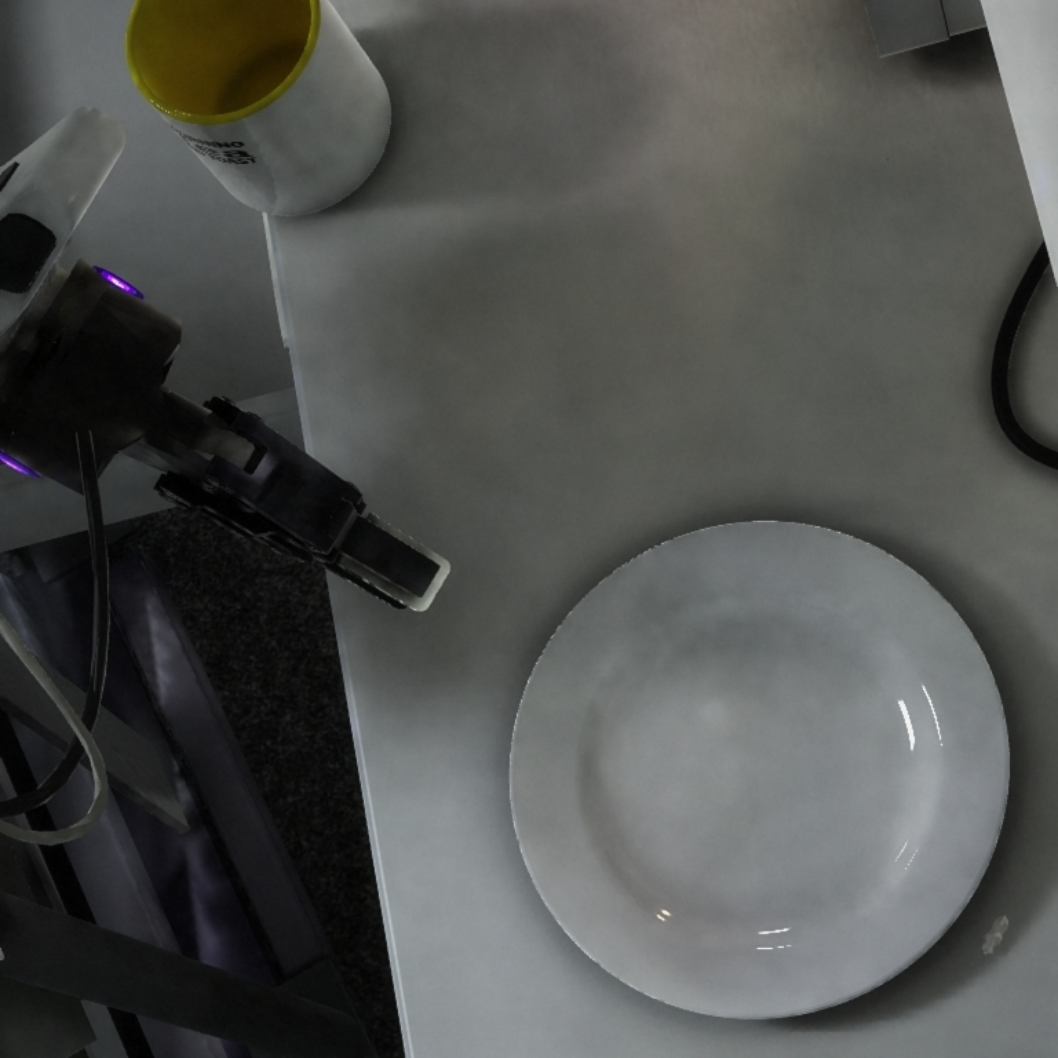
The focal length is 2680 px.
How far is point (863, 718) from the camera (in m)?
1.005
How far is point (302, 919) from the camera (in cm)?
191.3
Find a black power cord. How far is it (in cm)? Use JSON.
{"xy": [1036, 274], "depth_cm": 103.4}
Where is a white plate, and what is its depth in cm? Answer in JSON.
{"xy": [747, 835], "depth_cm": 100.3}
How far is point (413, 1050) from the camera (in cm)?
101.7
